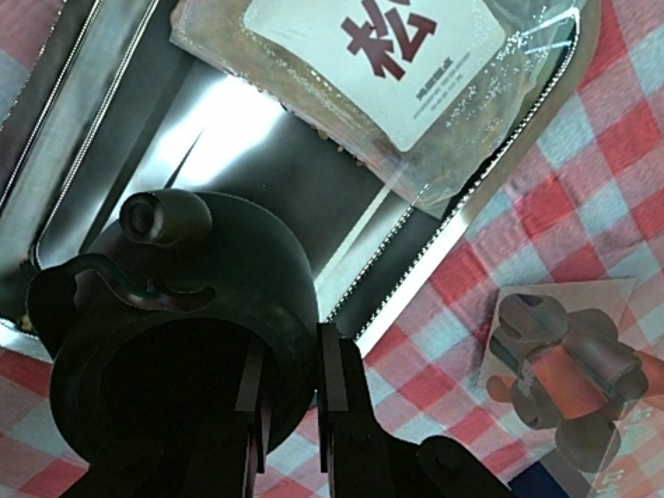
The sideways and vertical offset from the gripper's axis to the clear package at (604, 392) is 0.133 m to the right and 0.042 m down.
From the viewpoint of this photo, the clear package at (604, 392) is 0.164 m away.
